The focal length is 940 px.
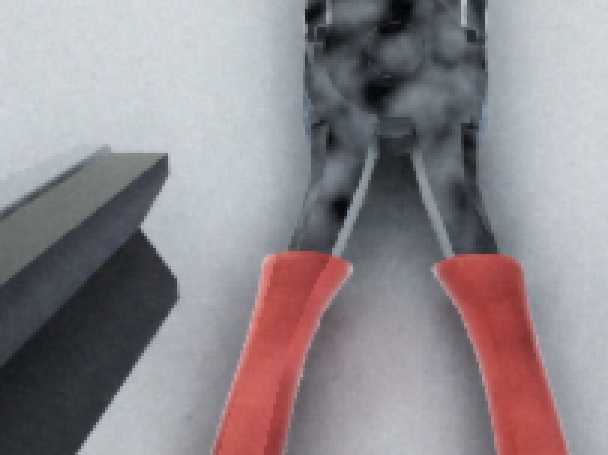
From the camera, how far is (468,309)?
0.455 ft

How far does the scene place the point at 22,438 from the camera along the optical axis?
7.9cm

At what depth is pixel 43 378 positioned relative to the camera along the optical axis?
0.286 ft

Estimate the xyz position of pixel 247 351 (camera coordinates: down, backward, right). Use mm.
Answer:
(18, -138, -8)

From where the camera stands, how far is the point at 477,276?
13.6 centimetres

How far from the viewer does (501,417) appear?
0.13m

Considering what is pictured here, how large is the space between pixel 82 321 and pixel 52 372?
0.01 m

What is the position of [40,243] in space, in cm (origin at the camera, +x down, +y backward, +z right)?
(0.2, -8.3, -2.2)

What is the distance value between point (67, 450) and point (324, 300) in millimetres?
63

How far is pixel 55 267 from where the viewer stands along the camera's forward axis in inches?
3.28

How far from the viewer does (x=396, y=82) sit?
0.15m

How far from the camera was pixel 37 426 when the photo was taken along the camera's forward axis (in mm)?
82

